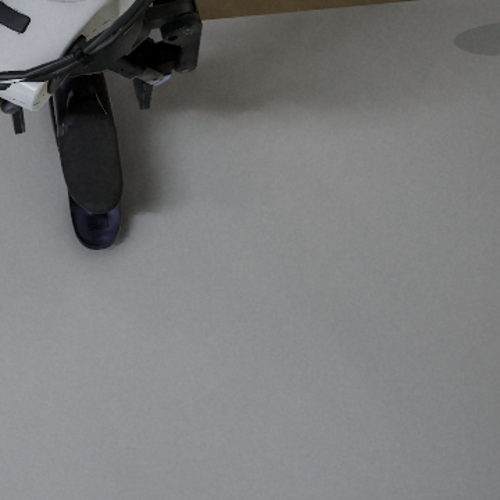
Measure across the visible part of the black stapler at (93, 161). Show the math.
True size ≈ 3.8 cm
Edge pixels: (62, 168), (119, 156)
Size in pixels = √((119 - 62)² + (168 - 156)²) = 58 px
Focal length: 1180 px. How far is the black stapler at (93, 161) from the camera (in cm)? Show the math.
Distance from the camera = focal length · true size / size in pixels = 1180 · 3.8 / 58 = 77.3 cm
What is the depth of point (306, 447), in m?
0.769
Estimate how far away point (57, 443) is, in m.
0.771
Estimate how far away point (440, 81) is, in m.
0.856
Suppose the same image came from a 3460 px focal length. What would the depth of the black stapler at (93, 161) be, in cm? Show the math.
Distance from the camera = focal length · true size / size in pixels = 3460 · 3.8 / 58 = 226.7 cm
